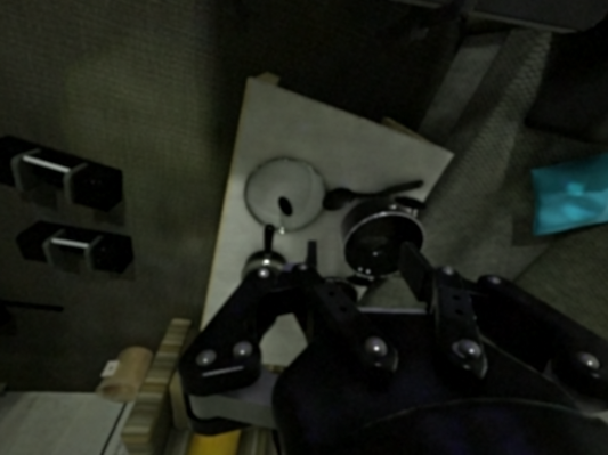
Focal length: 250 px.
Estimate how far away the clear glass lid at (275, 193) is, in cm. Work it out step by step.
Physical span: about 21.0 cm
Edge pixels: (244, 189), (321, 200)
Span in the image = sqrt((321 - 244)^2 + (200 - 189)^2) = 78 px
Depth = focal length * physical span / span in the image = 250 * 21.0 / 78 = 67.3 cm
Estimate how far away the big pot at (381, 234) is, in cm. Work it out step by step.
Physical span: about 23.4 cm
Edge pixels: (341, 244), (424, 239)
Span in the image = sqrt((424 - 341)^2 + (244 - 239)^2) = 83 px
Depth = focal length * physical span / span in the image = 250 * 23.4 / 83 = 70.5 cm
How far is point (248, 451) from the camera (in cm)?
154.8
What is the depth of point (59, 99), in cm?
91.4
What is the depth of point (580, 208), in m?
0.688
